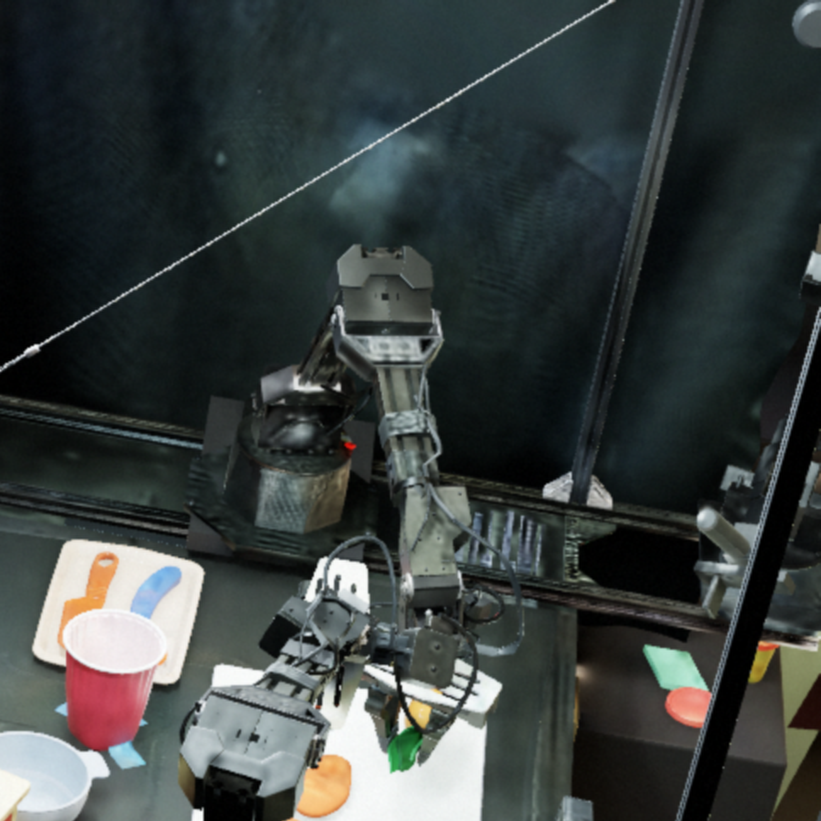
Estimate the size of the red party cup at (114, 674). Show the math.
Real size ≈ 13.2 cm
Opposite edges: (114, 609), (114, 745)
Apparent size = 745 − 609 = 136 px
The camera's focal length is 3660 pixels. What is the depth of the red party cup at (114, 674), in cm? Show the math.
Distance = focal length × real size / apparent size = 3660 × 13.2 / 136 = 355.2 cm
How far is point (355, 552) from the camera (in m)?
3.818
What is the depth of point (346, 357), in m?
3.486
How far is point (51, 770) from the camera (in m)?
3.479
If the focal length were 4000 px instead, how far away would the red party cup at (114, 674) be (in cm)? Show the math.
Distance = focal length × real size / apparent size = 4000 × 13.2 / 136 = 388.2 cm
